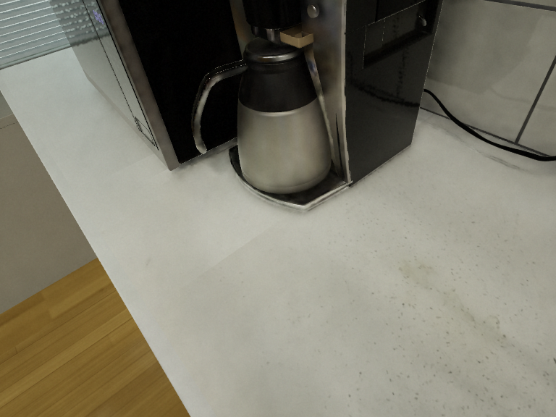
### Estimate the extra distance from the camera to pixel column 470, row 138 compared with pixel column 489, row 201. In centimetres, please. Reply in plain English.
The difference in camera distance, pixel column 470, row 138 minus pixel column 489, row 201, is 10.6 centimetres.

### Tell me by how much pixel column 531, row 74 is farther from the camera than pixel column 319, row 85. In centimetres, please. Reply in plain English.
Compared with pixel column 319, row 85, pixel column 531, row 74 is farther from the lens by 7.4 centimetres.

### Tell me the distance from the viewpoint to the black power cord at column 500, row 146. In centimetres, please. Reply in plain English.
The black power cord at column 500, row 146 sits 52.5 centimetres from the camera.

